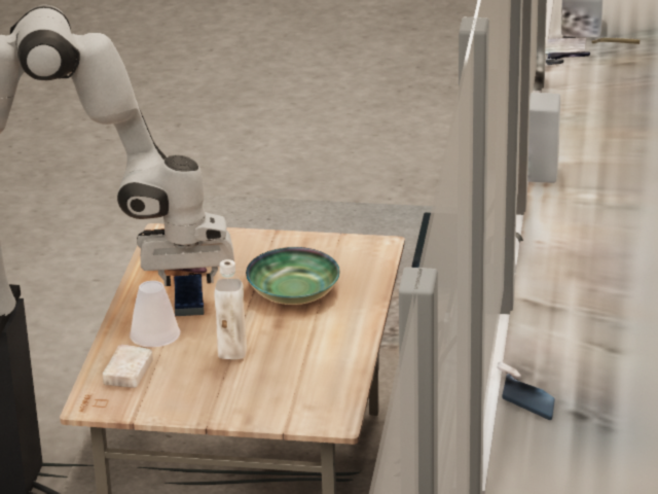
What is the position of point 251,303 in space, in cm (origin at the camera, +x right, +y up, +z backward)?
(-16.8, -12.1, -442.9)

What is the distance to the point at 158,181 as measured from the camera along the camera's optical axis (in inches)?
167.80

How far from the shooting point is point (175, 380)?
417.6 centimetres

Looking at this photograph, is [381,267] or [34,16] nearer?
[34,16]

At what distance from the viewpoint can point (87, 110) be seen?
4.184 metres

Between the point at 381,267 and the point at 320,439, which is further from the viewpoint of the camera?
the point at 381,267

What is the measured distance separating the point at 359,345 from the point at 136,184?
0.572 m

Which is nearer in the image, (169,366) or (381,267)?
(169,366)

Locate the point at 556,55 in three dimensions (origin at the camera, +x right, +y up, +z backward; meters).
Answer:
(0.506, 0.426, -4.554)

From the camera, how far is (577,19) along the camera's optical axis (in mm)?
4625

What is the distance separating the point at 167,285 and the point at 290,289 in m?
0.269

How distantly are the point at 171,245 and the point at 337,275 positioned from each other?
0.368 metres

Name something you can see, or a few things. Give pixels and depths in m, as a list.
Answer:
- translucent bottle (235, 344): 4.212 m
- dark rectangular block (187, 301): 4.389 m
- off-white sponge (128, 357): 4.207 m
- translucent white cup (154, 319): 4.269 m
- green bowl (284, 283): 4.479 m

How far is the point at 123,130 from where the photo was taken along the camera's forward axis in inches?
170.10

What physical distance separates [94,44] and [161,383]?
69.7 centimetres

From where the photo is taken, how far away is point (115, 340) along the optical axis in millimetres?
4314

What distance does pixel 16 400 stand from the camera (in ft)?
14.630

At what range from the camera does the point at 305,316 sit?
437.6 centimetres
